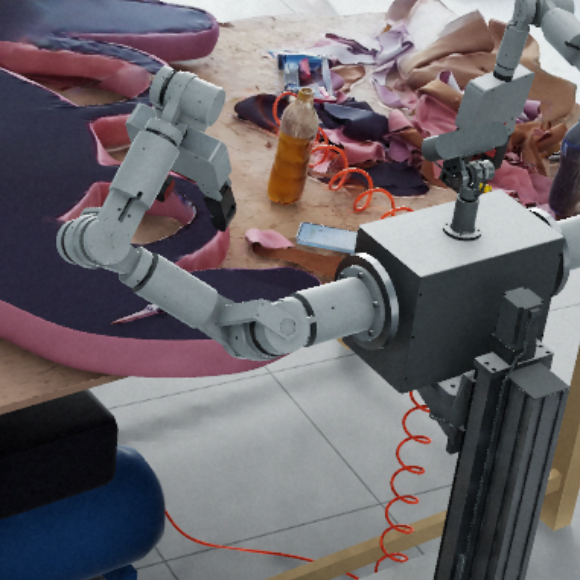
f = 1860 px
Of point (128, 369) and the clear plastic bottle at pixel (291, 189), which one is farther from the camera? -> Looks like the clear plastic bottle at pixel (291, 189).
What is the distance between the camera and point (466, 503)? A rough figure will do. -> I'd say 3.3 metres.
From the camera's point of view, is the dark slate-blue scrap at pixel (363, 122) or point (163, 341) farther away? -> Probably the dark slate-blue scrap at pixel (363, 122).
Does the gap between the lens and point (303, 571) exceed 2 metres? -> yes
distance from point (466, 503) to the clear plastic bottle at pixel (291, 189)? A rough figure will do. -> I'd say 1.0 metres.
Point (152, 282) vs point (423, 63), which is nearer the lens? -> Point (152, 282) is closer to the camera.
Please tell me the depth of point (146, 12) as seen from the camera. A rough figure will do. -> Roughly 4.5 metres.
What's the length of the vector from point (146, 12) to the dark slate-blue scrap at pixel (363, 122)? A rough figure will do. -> About 0.7 metres apart.
